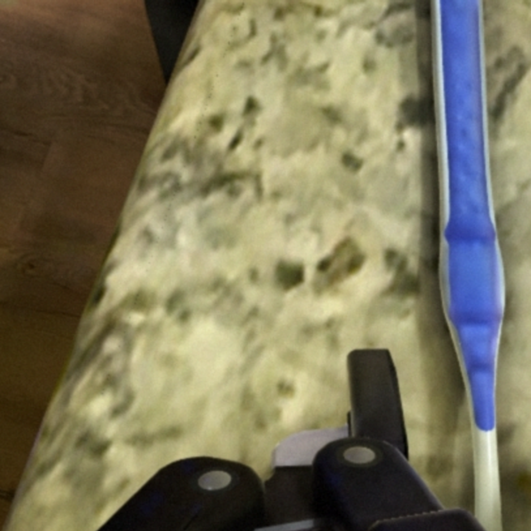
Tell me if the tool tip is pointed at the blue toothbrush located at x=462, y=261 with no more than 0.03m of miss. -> yes
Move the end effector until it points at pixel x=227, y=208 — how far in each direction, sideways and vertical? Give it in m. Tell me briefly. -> Move 0.051m to the left and 0.024m up to align with pixel x=227, y=208.
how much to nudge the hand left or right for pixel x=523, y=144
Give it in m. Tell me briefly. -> Looks like 0.014m to the right.
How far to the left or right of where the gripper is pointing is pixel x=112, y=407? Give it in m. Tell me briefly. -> About 0.074m to the left.
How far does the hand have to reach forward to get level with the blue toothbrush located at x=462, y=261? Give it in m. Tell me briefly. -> Approx. 0.030m.
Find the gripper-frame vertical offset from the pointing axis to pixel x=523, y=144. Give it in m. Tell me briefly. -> Looks like 0.036m up.
